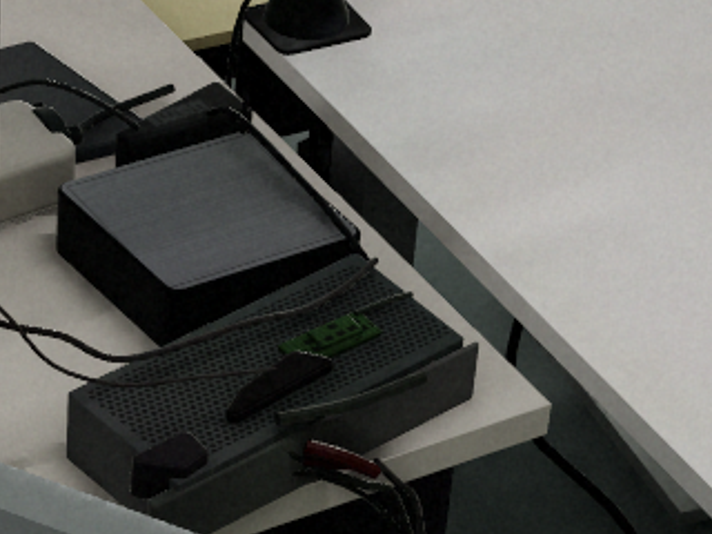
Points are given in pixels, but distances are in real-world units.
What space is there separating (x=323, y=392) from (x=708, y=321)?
0.27 meters

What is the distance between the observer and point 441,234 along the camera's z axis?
198.2 cm

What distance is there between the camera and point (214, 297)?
74.03 inches

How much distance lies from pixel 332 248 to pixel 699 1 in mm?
448

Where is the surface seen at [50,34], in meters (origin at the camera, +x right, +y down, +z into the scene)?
(-0.222, -0.169, 2.189)

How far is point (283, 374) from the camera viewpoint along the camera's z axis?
178.8cm

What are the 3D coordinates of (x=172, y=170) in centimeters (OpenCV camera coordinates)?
(-12.0, -6.3, 196.8)

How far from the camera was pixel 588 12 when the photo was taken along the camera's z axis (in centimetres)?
220.1

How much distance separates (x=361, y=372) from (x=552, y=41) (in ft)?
1.45

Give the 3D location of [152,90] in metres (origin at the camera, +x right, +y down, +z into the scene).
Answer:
(-0.144, -0.125, 2.139)

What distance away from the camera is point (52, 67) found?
2130mm

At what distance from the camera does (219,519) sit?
1752 mm

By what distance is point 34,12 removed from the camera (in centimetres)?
221.3

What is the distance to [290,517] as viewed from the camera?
1806 millimetres

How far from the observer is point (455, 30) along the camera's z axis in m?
2.17
